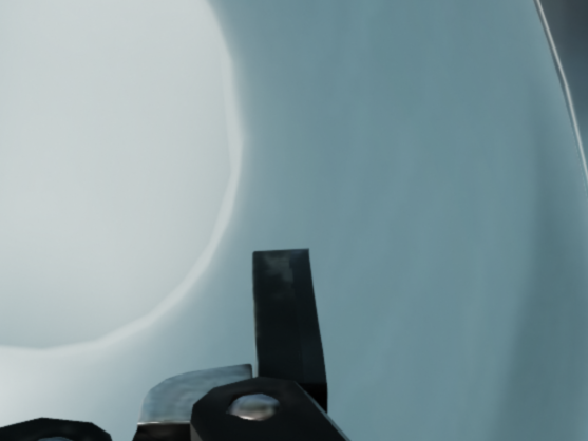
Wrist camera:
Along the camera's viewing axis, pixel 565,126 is 15.5 centimetres out.
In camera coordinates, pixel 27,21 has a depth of 27.3 centimetres.
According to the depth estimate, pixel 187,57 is 26.5 centimetres from the camera.
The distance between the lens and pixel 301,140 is 25.7 centimetres.
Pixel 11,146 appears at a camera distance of 28.4 centimetres.
